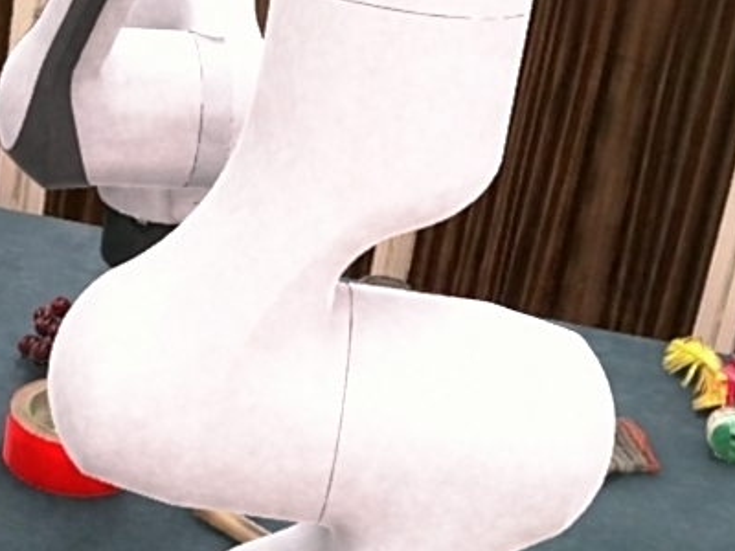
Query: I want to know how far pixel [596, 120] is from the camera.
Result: roughly 216 cm
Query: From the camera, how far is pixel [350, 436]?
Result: roughly 86 cm
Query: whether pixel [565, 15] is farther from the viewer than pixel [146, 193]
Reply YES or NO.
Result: YES
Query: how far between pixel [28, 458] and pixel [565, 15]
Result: roughly 97 cm
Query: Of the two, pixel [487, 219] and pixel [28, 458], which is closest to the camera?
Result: pixel [28, 458]
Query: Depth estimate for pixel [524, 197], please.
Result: roughly 226 cm
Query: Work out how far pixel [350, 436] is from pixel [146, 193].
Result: roughly 47 cm
